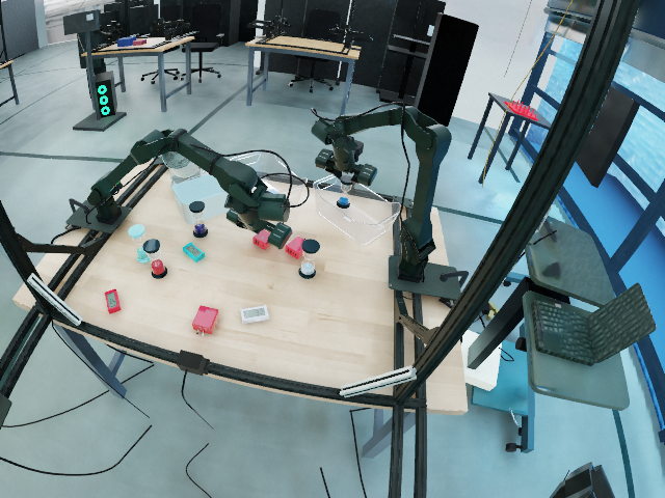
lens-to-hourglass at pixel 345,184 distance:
1050 millimeters
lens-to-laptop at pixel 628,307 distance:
804 millimeters
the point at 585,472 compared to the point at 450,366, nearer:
the point at 585,472
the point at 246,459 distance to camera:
1154 millimeters
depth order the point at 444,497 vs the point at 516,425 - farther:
the point at 516,425
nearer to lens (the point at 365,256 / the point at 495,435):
the point at 365,256
